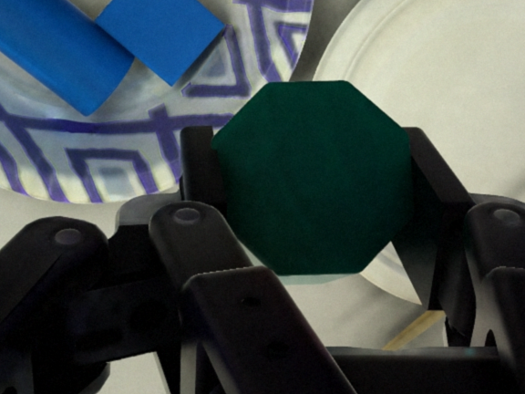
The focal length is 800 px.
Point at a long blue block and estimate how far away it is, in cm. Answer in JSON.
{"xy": [36, 19], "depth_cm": 26.8}
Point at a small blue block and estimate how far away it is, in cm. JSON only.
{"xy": [173, 20], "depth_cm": 28.1}
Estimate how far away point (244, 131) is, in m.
0.155
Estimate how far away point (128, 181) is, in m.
0.278
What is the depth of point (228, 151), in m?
0.155
